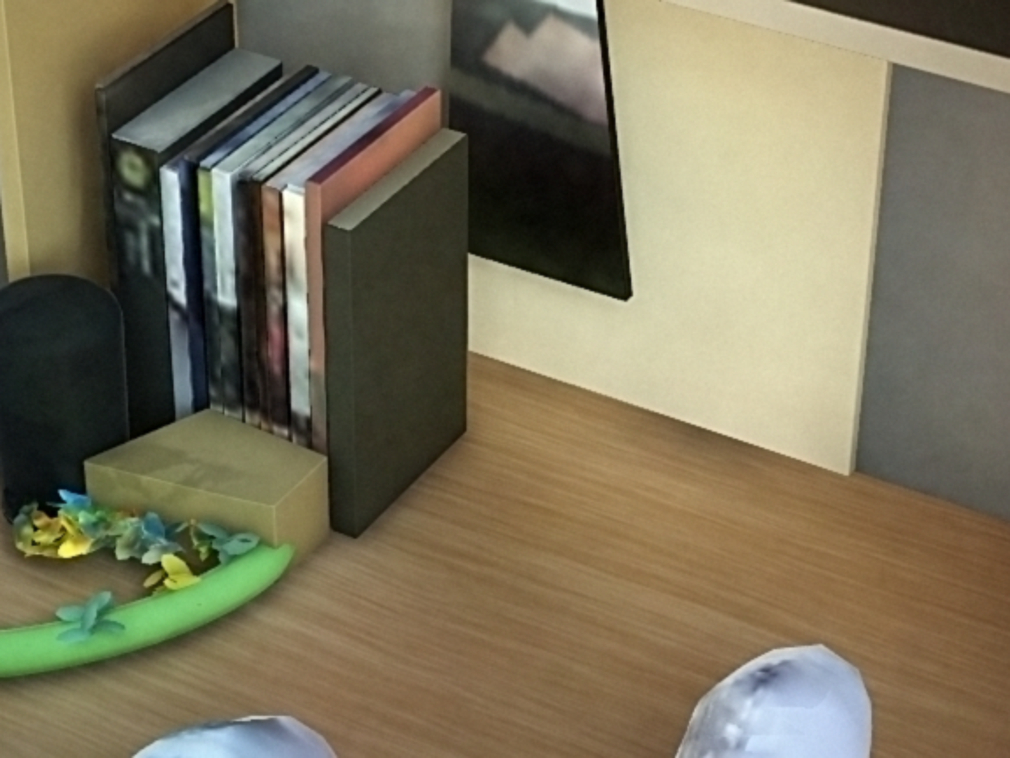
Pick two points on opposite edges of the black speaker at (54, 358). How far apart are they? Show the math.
Physical size ≈ 14.8 cm
Opposite edges: (45, 273), (69, 491)
Size in the image = √((69 - 45)² + (491 - 273)²) = 219 px
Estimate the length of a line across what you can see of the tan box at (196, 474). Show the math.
Physical size ≈ 15.2 cm
Opposite edges: (123, 444), (329, 531)
Size in the image = √((329 - 123)² + (531 - 444)²) = 224 px
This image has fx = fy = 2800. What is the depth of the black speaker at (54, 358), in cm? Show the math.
Distance from the camera = focal length · physical size / size in the image = 2800 · 14.8 / 219 = 189.2 cm
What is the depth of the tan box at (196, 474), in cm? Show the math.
Distance from the camera = focal length · physical size / size in the image = 2800 · 15.2 / 224 = 190.0 cm
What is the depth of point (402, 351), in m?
1.891
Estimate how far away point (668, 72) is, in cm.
188.9
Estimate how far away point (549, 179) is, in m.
1.960
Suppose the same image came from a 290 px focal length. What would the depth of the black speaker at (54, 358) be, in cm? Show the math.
Distance from the camera = focal length · physical size / size in the image = 290 · 14.8 / 219 = 19.6 cm
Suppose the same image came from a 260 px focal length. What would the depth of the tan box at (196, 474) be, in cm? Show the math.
Distance from the camera = focal length · physical size / size in the image = 260 · 15.2 / 224 = 17.6 cm
